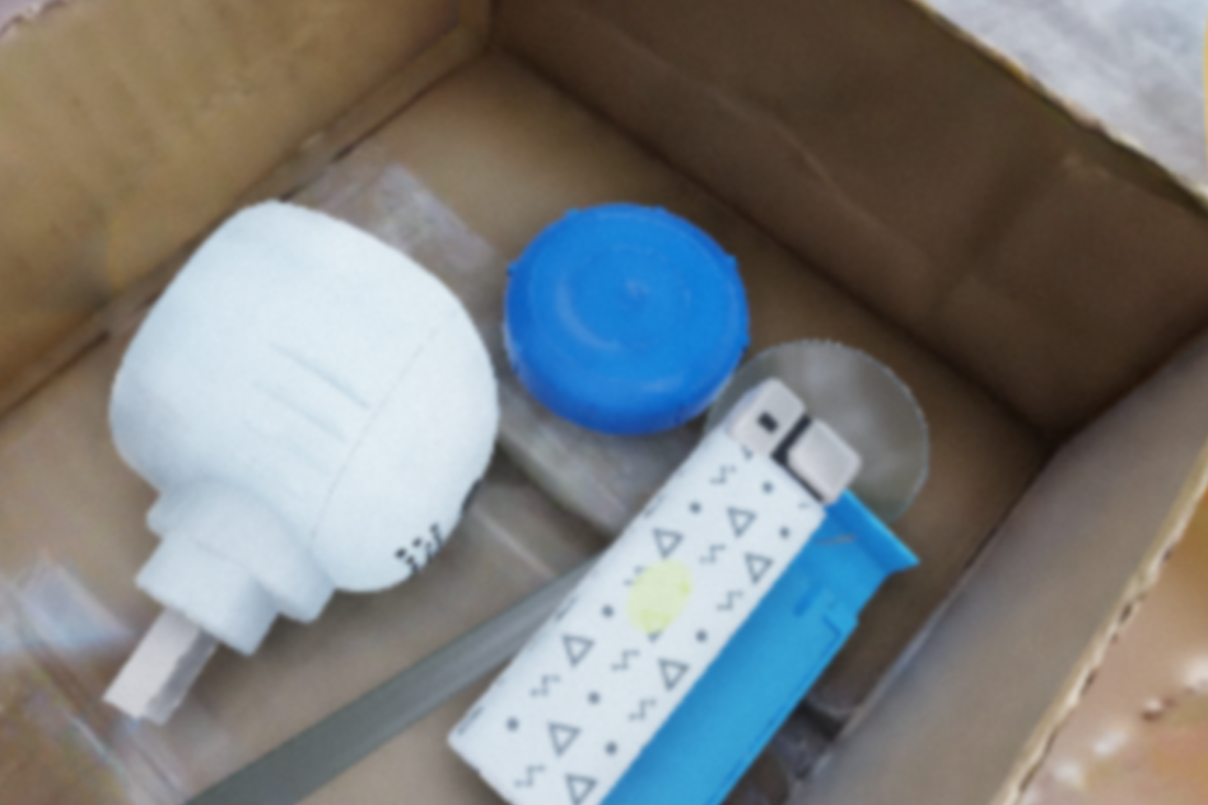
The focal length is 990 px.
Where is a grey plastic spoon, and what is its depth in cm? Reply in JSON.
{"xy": [404, 701], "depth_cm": 17.0}
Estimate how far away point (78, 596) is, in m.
0.182
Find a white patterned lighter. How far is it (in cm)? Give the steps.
Position in the image: (695, 544)
Edge pixels: (503, 794), (823, 423)
Size in pixels = √((823 - 503)² + (794 - 423)²) = 490 px
Physical size ≈ 8.1 cm
Depth = focal length · physical size / size in pixels = 990 · 8.1 / 490 = 16.4 cm
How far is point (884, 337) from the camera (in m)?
0.211
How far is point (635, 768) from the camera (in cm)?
16.3
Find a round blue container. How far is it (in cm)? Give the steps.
Position in the image: (596, 337)
Edge pixels: (504, 318), (748, 318)
Size in pixels = 748 - 504 = 244 px
Physical size ≈ 4.8 cm
Depth = focal length · physical size / size in pixels = 990 · 4.8 / 244 = 19.5 cm
